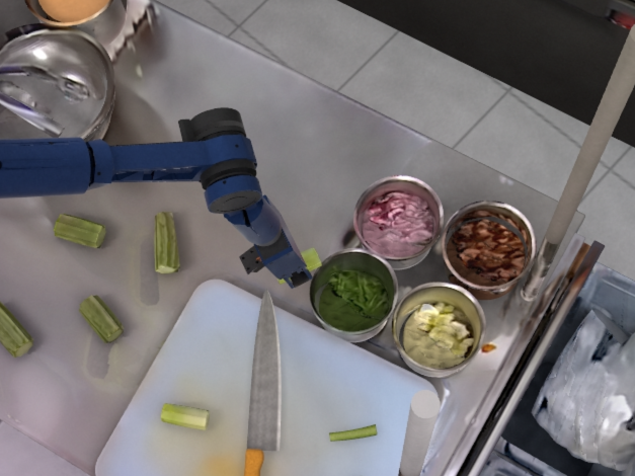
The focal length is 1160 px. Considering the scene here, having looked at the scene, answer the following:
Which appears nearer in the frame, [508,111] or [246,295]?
[246,295]

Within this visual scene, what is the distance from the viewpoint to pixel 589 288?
2.108 meters

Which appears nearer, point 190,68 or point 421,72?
point 190,68

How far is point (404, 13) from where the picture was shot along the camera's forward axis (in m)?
2.745

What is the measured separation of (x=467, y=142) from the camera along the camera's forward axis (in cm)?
272.8

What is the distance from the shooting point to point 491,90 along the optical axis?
2771mm

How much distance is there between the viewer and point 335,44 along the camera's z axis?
2.831 meters

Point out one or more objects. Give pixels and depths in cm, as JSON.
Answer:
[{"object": "steel container", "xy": [429, 197], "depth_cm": 169.1}, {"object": "knife", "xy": [266, 401], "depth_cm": 163.5}]

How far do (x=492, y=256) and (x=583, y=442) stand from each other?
51.5cm

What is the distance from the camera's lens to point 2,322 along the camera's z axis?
1.694 m

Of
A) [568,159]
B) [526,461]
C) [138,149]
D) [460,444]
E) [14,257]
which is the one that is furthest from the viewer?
[568,159]

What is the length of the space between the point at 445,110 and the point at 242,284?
3.815 ft

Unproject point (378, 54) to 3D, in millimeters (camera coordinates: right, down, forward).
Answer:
(148, -447, 2817)

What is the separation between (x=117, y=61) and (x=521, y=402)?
3.874ft

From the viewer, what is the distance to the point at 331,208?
1.773 meters

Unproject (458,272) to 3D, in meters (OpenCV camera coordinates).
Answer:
(0.202, 0.050, 1.663)

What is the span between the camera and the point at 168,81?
185.9 cm

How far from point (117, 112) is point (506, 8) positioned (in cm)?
101.2
